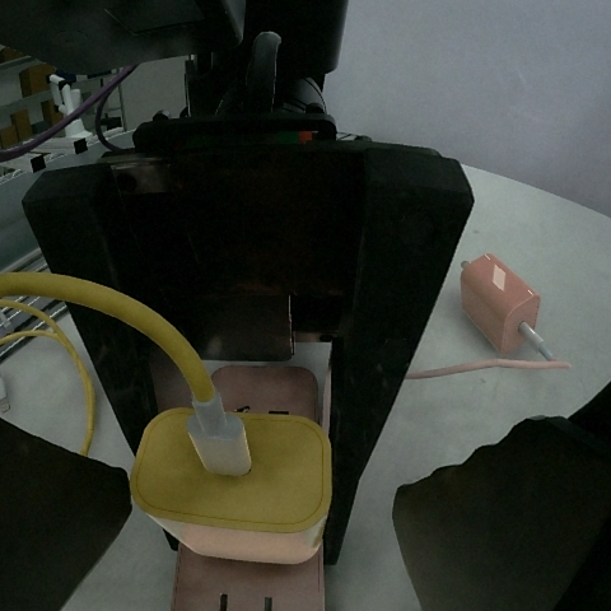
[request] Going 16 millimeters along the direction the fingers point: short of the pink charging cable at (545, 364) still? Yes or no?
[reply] yes
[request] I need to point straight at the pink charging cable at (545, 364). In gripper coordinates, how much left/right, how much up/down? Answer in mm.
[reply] right: 106 millimeters; up: 18 millimeters
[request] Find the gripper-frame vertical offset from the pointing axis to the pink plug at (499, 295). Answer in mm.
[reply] up: 38 millimeters
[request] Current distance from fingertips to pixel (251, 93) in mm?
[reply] 98 millimeters
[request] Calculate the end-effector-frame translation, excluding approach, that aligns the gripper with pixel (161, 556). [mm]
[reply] left: 41 millimeters; down: 51 millimeters
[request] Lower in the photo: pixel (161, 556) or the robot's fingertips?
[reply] pixel (161, 556)
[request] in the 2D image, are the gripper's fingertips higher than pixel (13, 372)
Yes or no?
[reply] no
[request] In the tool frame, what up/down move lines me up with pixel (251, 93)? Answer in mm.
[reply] up: 98 millimeters
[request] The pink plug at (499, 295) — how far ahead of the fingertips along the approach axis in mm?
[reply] 90 millimeters
